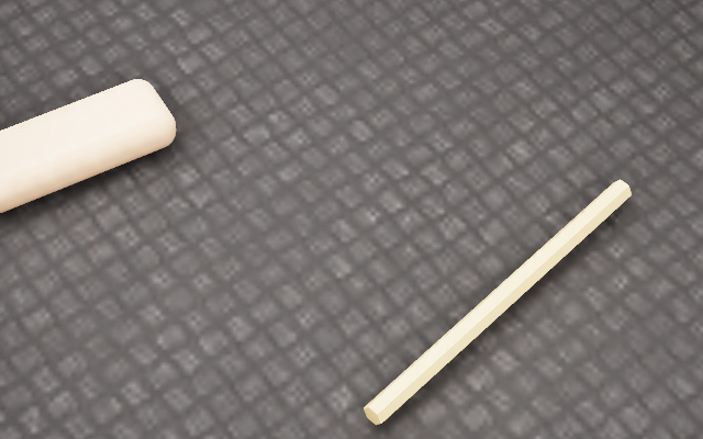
The surface at column 674, row 143 is further than the surface at column 134, row 419 by how much? [cm]
about 6.4 cm
What's the depth to the thin yellow stick at column 432, row 364? [cm]
about 43.4 cm
Camera distance of the surface at column 236, row 296? [cm]
about 45.1 cm
Give the depth of the tan rectangular bar at column 115, row 119 relative to the camera. [cm]
about 47.0 cm
Straight-line distance, the tan rectangular bar at column 115, row 119 to the thin yellow stick at column 432, row 364? [cm]
about 11.2 cm
From where this photo was taken, how far away is the surface at column 263, row 301? [cm]
about 45.1 cm
